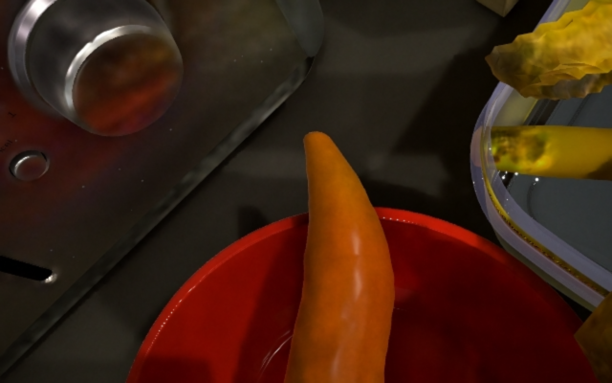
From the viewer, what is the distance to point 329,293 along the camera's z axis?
0.456 feet

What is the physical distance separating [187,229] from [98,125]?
0.343 feet

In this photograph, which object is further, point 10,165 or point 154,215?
point 154,215

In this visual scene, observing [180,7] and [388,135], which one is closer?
[180,7]

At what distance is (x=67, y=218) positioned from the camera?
0.168 metres

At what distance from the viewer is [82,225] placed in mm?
174

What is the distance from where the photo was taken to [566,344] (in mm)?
148

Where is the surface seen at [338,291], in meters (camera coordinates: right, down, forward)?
(0.008, 0.025, 0.138)

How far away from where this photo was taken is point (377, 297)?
0.140 m

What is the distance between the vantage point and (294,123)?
9.18 inches

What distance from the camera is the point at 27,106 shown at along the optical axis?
0.440 ft

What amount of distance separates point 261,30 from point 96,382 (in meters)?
0.154

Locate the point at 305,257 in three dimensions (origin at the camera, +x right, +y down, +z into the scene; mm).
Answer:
(0, 18, 149)

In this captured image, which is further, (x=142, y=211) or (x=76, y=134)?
(x=142, y=211)

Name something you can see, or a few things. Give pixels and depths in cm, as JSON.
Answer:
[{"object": "orange carrot", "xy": [342, 224], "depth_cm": 14.3}]

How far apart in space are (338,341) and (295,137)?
0.370 feet

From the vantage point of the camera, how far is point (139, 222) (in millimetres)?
198

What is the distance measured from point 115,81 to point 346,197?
6.3 centimetres
